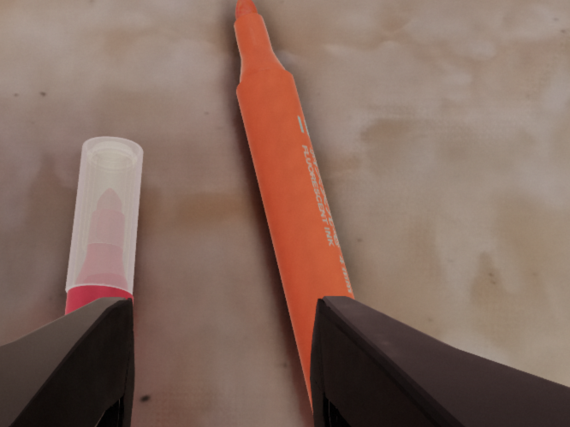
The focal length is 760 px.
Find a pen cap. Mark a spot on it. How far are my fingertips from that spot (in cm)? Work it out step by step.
Where the fingertips would meet: pixel (222, 344), depth ≈ 10.4 cm
Pen cap: pixel (109, 210), depth ≈ 17.2 cm
Ahead = object depth - fingertip depth = 17.2 - 10.4 = 6.8 cm
Right of the fingertips ≈ -2.5 cm
Down from the fingertips ≈ -2.1 cm
Total distance = √(ahead² + right² + down²) = √(6.8² + (-2.5)² + (-2.1)²) = 7.5 cm
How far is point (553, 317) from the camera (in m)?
0.181
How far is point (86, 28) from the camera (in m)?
0.207
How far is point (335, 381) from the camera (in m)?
0.080
